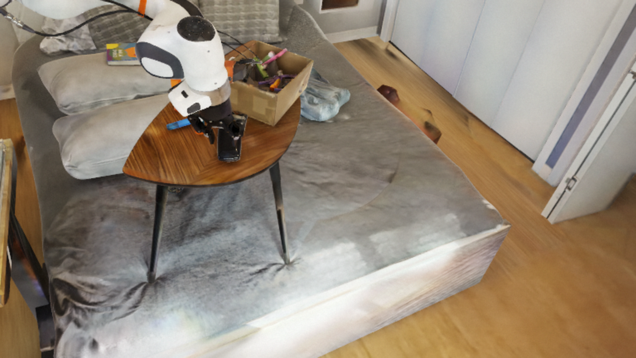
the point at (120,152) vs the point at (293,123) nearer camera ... The point at (293,123)
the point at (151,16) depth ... 3 feet
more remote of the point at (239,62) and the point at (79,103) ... The point at (79,103)
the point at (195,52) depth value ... 3 feet
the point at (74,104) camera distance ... 6 feet
